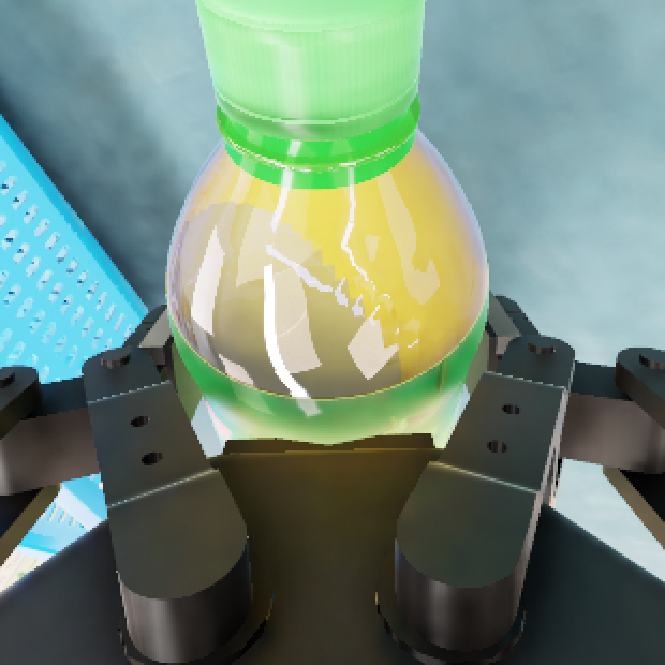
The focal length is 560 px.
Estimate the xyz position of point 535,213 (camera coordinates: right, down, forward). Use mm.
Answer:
(69, -41, 184)

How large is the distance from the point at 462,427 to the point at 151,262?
0.743ft

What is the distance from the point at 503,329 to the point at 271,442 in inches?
2.18

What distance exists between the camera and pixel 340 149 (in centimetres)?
7.5

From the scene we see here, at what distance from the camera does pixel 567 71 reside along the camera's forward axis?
14.4cm

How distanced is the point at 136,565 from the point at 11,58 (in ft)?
0.703

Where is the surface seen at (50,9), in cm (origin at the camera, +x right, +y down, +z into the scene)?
(-9.5, -10.9, 17.8)

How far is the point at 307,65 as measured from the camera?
63 millimetres

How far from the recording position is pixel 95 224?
262mm

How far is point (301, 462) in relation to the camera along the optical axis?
0.082 metres

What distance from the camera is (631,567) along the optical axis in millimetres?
64

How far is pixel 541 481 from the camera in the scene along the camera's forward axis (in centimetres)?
6.7

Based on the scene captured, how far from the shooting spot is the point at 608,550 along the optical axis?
67 millimetres

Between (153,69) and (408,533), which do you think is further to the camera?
(153,69)

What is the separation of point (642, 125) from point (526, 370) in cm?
9.8

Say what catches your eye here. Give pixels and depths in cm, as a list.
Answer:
- green tea bottle (327, 301): 8.5 cm
